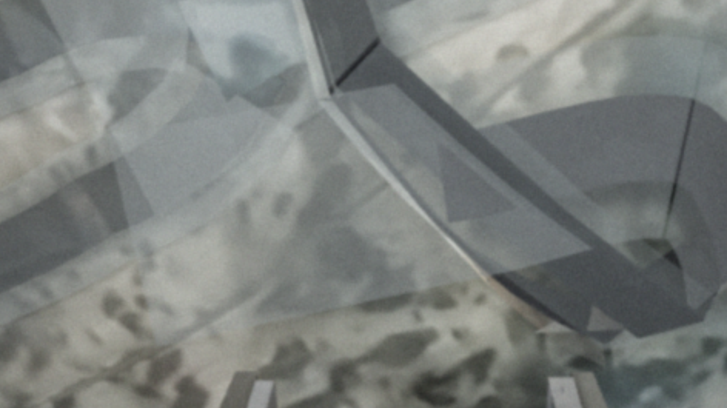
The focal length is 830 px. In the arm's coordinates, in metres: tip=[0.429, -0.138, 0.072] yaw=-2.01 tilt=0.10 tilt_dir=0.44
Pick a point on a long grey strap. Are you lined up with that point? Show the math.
Long grey strap: pixel (445, 171)
Where the gripper would land: (444, 195)
Gap right in the image: about 0.001 m
Gap up in the image: about 0.006 m
Image right, in the arm's axes = (cos(yaw), sin(yaw)) = (cos(-2.01), sin(-2.01)) = (-0.425, -0.905)
Image up, in the arm's axes = (-sin(yaw), cos(yaw)) = (0.905, -0.425)
Move = gap right * image right + gap up * image up = 0.001 * (-0.425, -0.905) + 0.006 * (0.905, -0.425) = (0.005, -0.003) m
New position = tip + move = (0.429, -0.138) + (0.005, -0.003) = (0.434, -0.141) m
Length of the move = sqrt(0.005^2 + (-0.003)^2) = 0.006 m
Lined up (within 0.02 m)? 0.006 < 0.02, so yes
